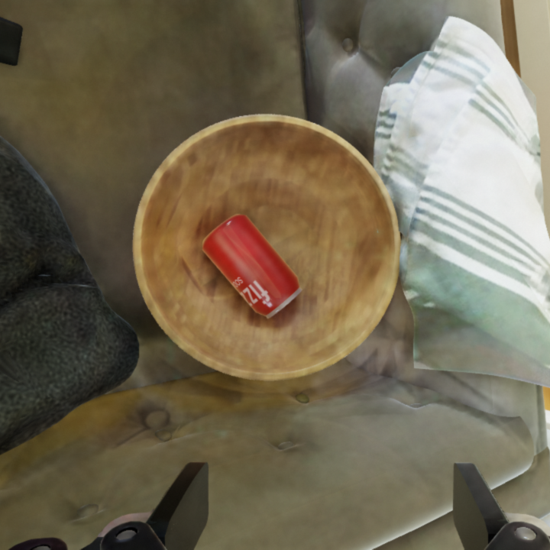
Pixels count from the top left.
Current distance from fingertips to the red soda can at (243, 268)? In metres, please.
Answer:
about 0.377 m
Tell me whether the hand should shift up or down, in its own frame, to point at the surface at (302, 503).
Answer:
down
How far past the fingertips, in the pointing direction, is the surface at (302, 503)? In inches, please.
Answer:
about 6.6 in
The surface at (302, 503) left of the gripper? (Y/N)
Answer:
Y
